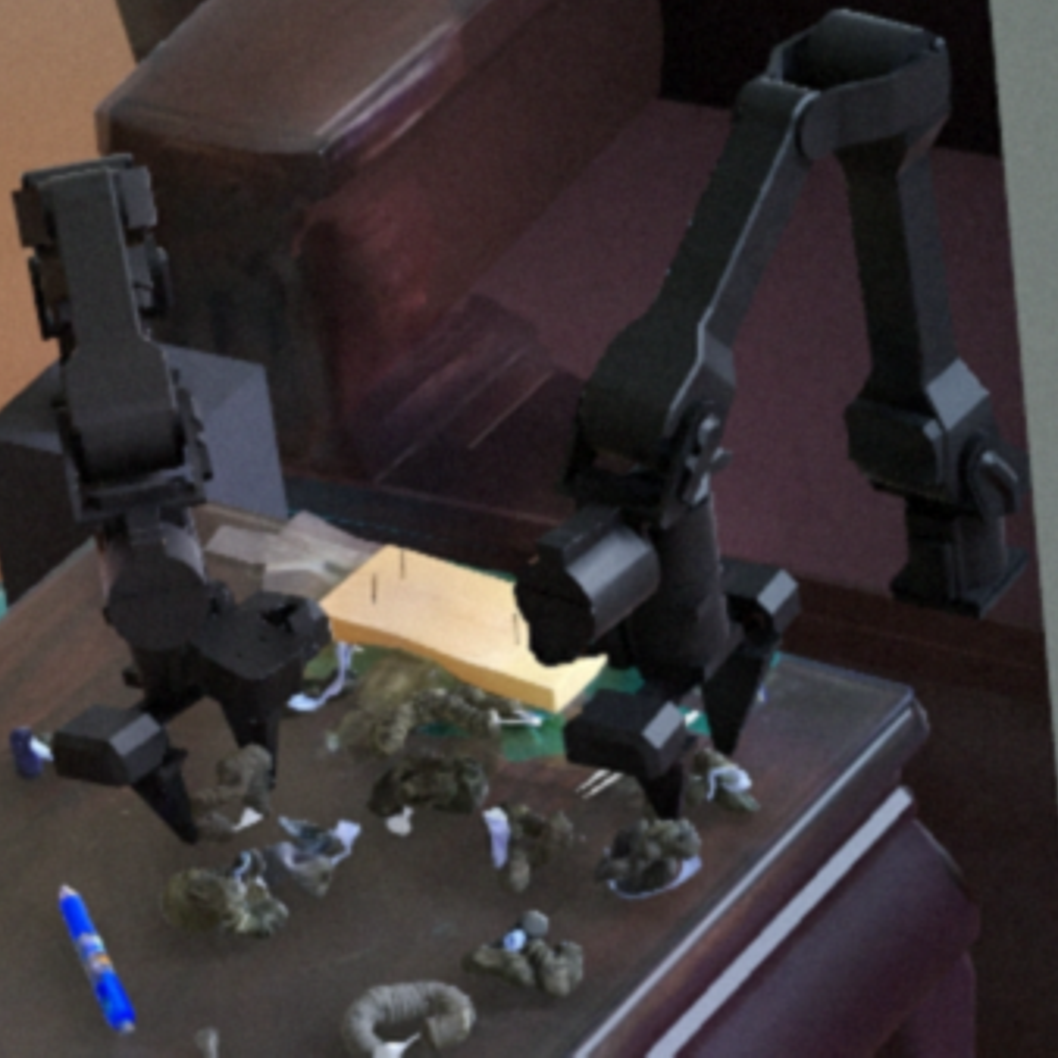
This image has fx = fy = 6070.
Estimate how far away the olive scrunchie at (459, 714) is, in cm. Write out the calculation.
Physical size ≈ 9.1 cm
Endpoints: (370, 730), (519, 704)
Size in pixels = √((519 − 370)² + (730 − 704)²) = 151 px
Distance = focal length × physical size ÷ size in pixels = 6070 × 9.1 ÷ 151 = 365.8 cm
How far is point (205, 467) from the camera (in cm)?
344.0
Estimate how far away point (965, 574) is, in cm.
363.9
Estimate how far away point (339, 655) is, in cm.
366.4
